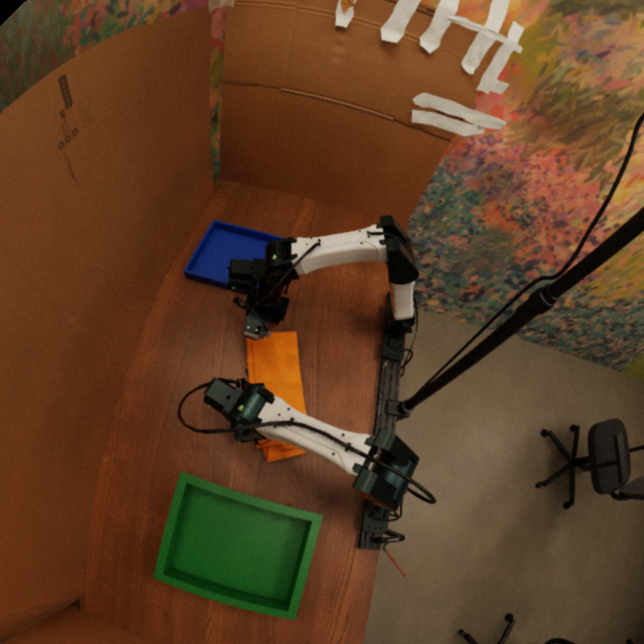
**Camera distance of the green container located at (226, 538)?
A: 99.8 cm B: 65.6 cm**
B: 65.6 cm

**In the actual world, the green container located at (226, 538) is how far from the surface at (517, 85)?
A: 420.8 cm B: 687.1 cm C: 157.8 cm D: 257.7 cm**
C: 157.8 cm

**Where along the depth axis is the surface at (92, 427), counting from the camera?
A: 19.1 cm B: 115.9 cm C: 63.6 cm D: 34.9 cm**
C: 63.6 cm

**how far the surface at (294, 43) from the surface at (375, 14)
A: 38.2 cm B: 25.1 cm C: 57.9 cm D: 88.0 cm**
B: 25.1 cm

